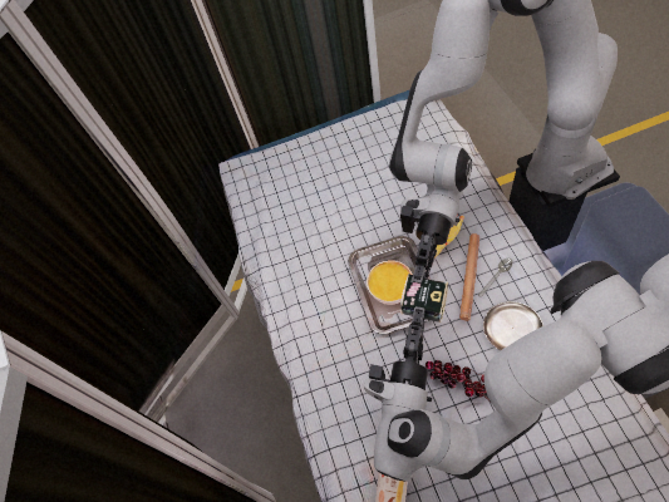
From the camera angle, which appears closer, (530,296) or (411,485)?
(411,485)

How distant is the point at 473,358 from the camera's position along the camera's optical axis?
1326 mm

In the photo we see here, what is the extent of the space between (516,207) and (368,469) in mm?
903

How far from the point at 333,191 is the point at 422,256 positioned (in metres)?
0.48

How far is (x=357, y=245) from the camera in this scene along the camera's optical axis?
1527 millimetres

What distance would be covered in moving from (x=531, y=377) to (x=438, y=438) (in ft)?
0.80

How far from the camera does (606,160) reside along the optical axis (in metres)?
1.48

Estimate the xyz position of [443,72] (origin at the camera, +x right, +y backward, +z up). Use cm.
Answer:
(21.8, -111.4, 35.7)

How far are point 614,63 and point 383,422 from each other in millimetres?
928

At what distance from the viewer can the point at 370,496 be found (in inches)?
47.24

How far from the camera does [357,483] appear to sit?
1.22 metres

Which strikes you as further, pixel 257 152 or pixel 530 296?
pixel 257 152

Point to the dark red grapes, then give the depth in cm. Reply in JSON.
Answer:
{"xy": [454, 369], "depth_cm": 129.8}

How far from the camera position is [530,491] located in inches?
45.94

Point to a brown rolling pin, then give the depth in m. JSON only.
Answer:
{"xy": [471, 274], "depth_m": 1.411}

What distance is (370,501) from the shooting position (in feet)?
3.92

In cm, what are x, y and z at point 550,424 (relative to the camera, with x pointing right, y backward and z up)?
(47.2, -122.7, -38.0)

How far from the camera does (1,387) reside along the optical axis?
0.62 m

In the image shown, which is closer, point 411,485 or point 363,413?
point 411,485
